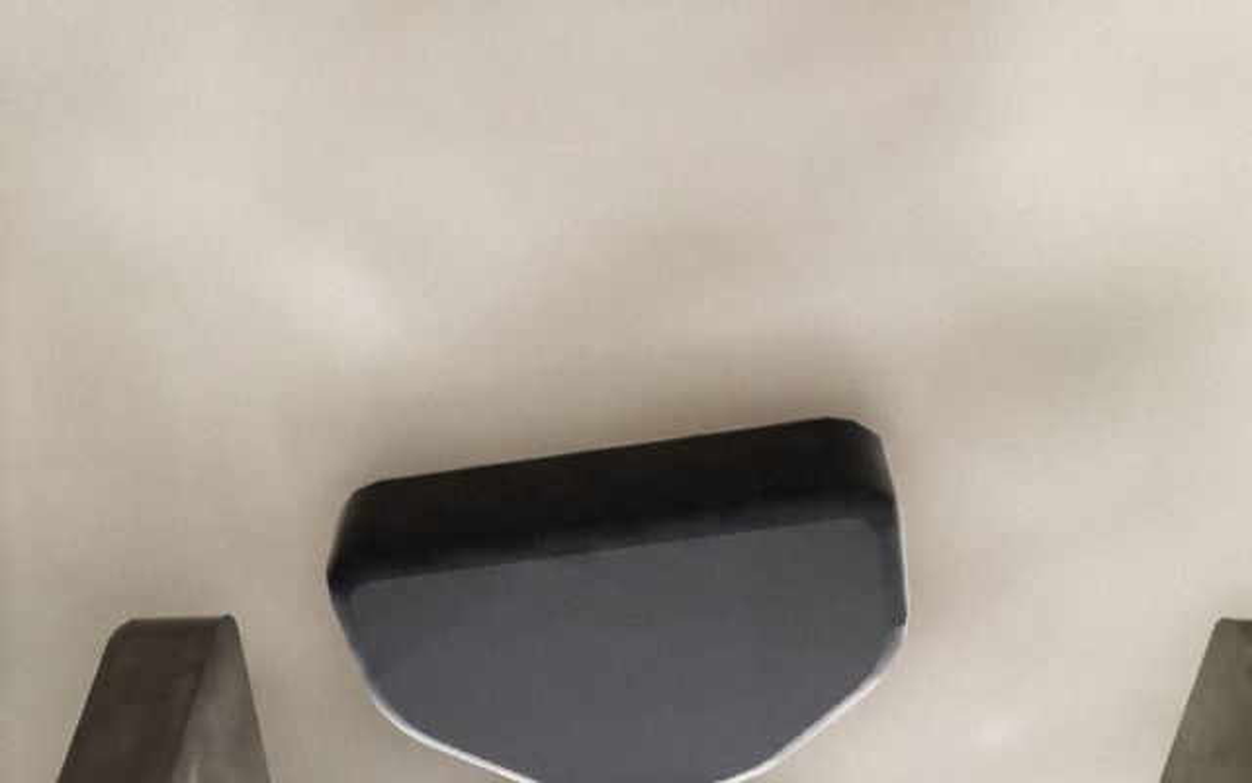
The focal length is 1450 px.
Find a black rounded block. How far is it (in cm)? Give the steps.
Location: (628, 599)
Edge pixels: (354, 658), (907, 581)
Size in pixels = sqrt((907 - 354)**2 + (658 - 581)**2) = 558 px
Actual size ~ 3.9 cm
Distance from the camera = focal length * actual size / size in pixels = 1450 * 3.9 / 558 = 10.1 cm
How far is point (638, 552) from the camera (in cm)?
9.7
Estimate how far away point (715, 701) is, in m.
0.10
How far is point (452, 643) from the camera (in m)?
0.10
